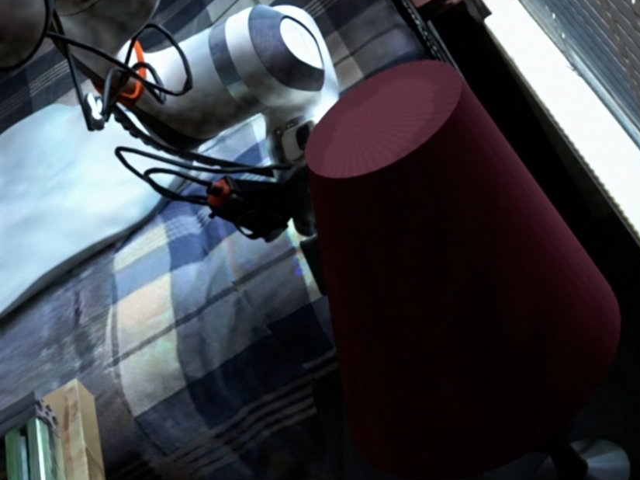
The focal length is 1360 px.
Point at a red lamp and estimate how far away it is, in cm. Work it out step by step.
Pixel: (486, 293)
Endpoints: (434, 60), (499, 467)
Size in pixels = sqrt((499 - 434)**2 + (467 - 60)**2) = 412 px
Physical size ~ 27.7 cm
Depth = focal length * physical size / size in pixels = 1360 * 27.7 / 412 = 91.4 cm
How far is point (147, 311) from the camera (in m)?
1.561
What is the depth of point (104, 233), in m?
1.703
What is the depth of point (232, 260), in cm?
156.0
